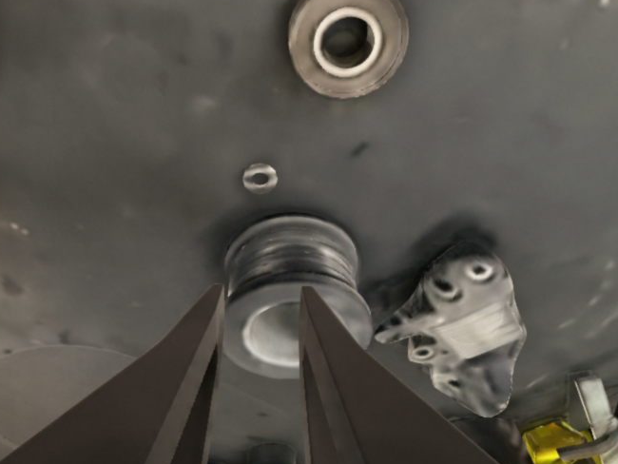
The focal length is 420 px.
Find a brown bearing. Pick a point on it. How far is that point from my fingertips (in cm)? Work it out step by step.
Where the fingertips would meet: at (262, 303), depth ≈ 11.2 cm
Brown bearing: at (335, 73), depth ≈ 12.8 cm
Forward = object depth − fingertip depth = 12.8 − 11.2 = 1.6 cm
Right of the fingertips ≈ 2.2 cm
Down from the fingertips ≈ -6.5 cm
Distance = √(forward² + right² + down²) = √(1.6² + 2.2² + (-6.5)²) = 7.0 cm
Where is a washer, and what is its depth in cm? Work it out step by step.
Pixel: (272, 179)
Edges: (243, 178), (277, 178)
Span in the image = 277 − 243 = 34 px
Real span ≈ 1.3 cm
Distance from the camera = focal length × real span / span in the image = 420 × 1.3 / 34 = 16.1 cm
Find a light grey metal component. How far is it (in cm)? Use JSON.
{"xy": [453, 330], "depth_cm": 17.7}
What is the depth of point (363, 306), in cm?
14.7
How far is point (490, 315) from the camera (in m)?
0.171
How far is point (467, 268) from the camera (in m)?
0.164
